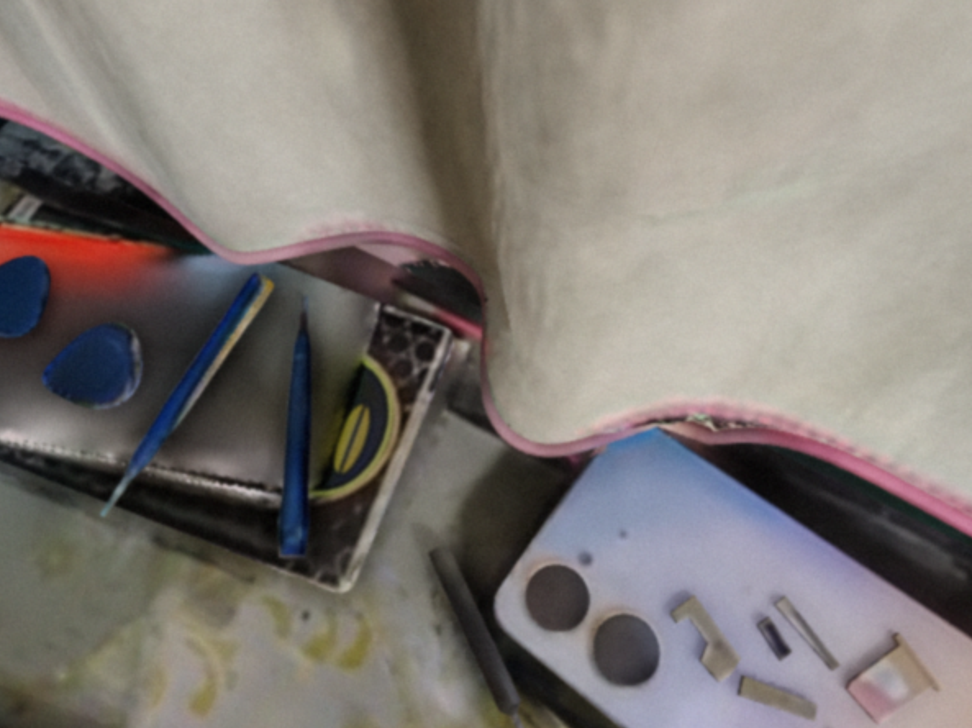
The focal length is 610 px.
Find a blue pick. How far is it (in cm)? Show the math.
Location: (82, 371)
Edges: (68, 400), (135, 333)
Size in pixels = sqrt((135 - 68)^2 + (400 - 333)^2) = 95 px
Real size: about 3.0 cm
Depth = focal length * real size / size in pixels = 610 * 3.0 / 95 = 19.3 cm
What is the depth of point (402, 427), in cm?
19.1
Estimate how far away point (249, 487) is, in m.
0.186
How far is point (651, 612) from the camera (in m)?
0.162
